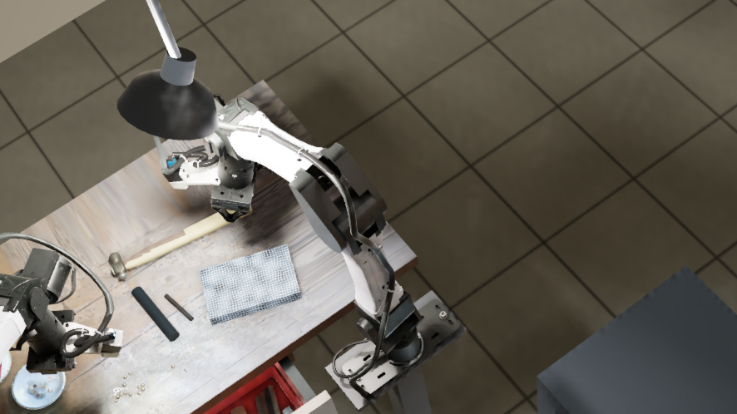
**Pixel (396, 262) is how far from the camera? Reply in plain English.**
Pixel (396, 262) sits about 2.07m away.

**how far pixel (607, 381) from the wooden handled hammer near (153, 250)
Reply in plain English.**
approx 0.88m

**Estimate the camera's range to the brown utensil near (236, 412). Reply in plain English.**
That's 2.12m.

**depth of the thick black cylinder near (141, 296)
Reply in plain English.**
Its depth is about 2.07m.

**Pixel (28, 373) farther than pixel (225, 123) by? Reply in plain English.**
Pixel (28, 373) is 0.29m farther back.

**So how far away from us is the wooden handled hammer near (153, 250) in this picture? Reply in plain English.**
Depth: 2.12m.

